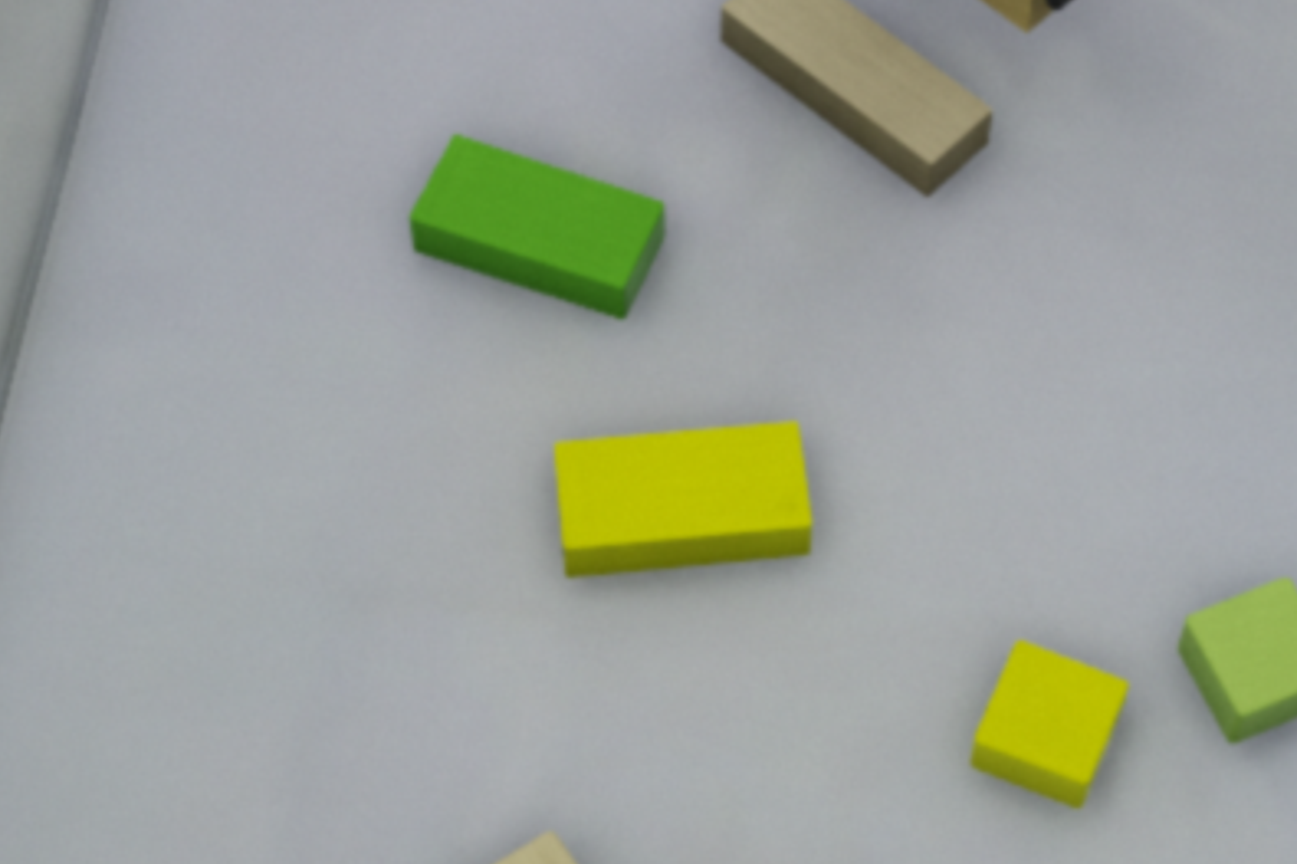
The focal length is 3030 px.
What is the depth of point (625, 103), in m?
0.78
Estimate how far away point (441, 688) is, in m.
0.69
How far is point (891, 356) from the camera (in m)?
0.75
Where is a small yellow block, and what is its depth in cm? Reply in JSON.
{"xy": [1065, 730], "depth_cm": 68.4}
